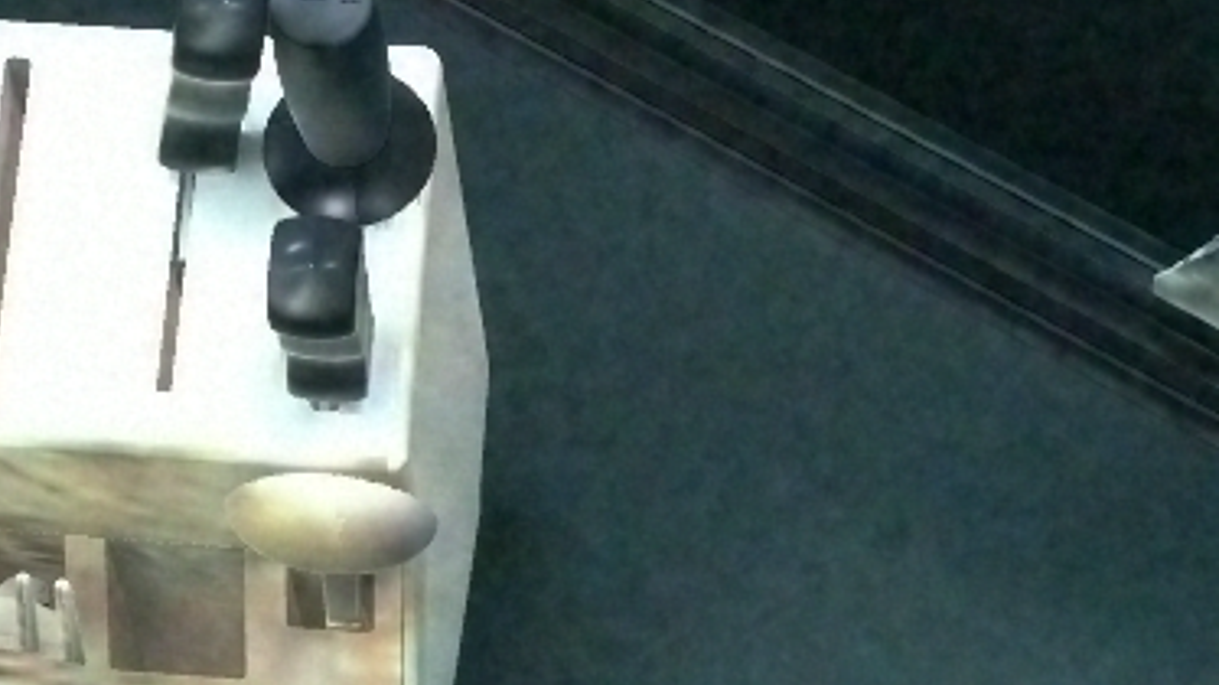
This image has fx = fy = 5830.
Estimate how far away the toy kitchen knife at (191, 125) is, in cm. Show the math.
Real size: about 1.2 cm
Edge pixels: (160, 121), (241, 133)
Size in the image = sqrt((241 - 160)^2 + (133 - 121)^2) = 82 px
Distance from the camera = focal length * real size / size in the image = 5830 * 1.2 / 82 = 85.3 cm
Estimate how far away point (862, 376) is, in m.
1.017
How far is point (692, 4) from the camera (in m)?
1.078
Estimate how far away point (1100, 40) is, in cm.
101.6
